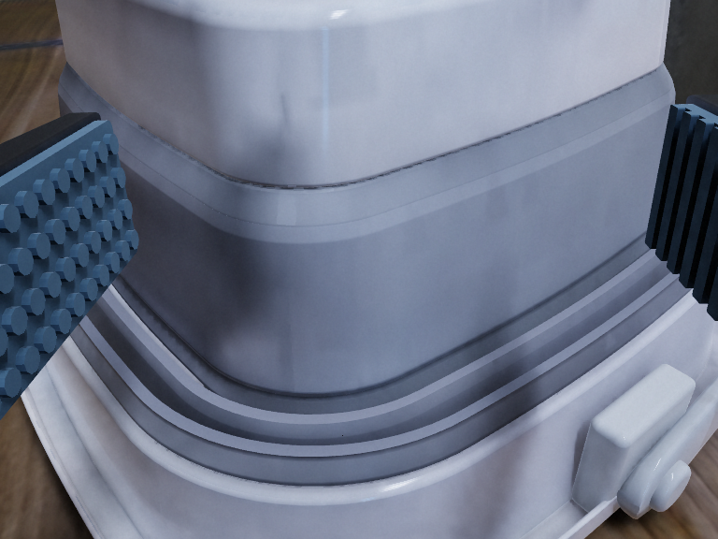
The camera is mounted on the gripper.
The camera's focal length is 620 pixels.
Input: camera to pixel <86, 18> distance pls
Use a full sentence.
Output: The distance from the camera to pixel <86, 18> is 153 mm.
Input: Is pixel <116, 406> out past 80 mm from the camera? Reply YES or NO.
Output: YES
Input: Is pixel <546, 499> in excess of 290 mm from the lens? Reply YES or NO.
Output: NO
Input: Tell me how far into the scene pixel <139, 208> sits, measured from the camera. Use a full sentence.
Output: The image puts pixel <139, 208> at a depth of 150 mm.
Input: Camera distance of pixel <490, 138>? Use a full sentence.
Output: The distance between the lens and pixel <490, 138> is 135 mm.
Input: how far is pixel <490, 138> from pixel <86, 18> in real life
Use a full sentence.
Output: The estimated distance from pixel <490, 138> to pixel <86, 18> is 102 mm.
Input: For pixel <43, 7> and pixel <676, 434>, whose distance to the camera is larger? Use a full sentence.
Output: Seen from the camera, of pixel <43, 7> and pixel <676, 434> the further one is pixel <43, 7>.
